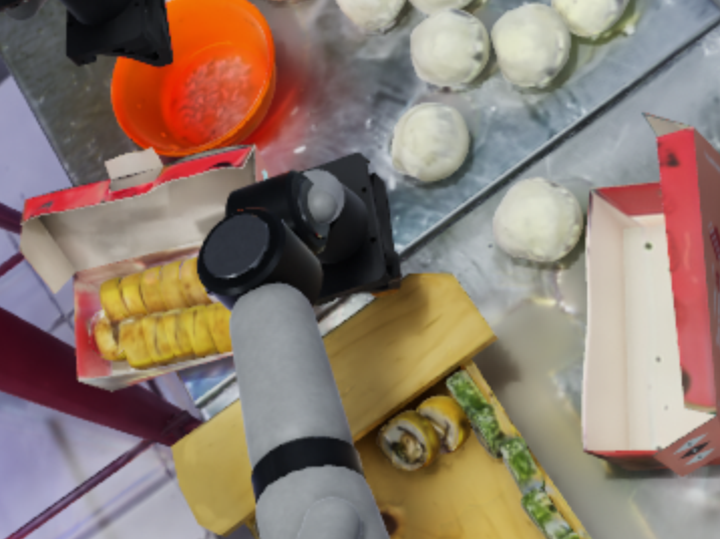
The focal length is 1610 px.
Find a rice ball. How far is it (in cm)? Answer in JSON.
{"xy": [533, 214], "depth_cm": 128.6}
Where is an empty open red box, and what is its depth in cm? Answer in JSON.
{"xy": [634, 413], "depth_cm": 126.2}
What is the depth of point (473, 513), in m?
1.218
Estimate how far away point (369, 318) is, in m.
1.268
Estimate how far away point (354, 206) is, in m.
1.138
